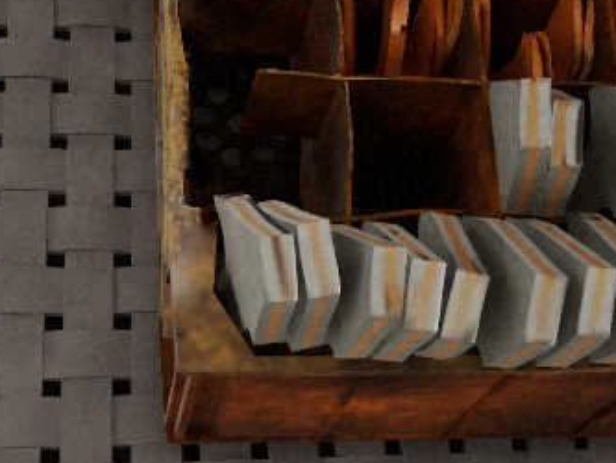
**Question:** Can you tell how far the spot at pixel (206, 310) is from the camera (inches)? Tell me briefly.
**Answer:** 19.3 inches, roughly.

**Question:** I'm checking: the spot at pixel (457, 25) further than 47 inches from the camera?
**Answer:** No

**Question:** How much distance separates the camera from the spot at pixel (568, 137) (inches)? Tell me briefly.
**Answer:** Somewhere near 18.9 inches.

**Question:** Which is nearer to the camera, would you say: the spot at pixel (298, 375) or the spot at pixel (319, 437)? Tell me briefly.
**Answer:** Going with the spot at pixel (298, 375).

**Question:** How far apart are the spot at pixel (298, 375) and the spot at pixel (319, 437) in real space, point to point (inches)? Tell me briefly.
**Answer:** 4.1 inches

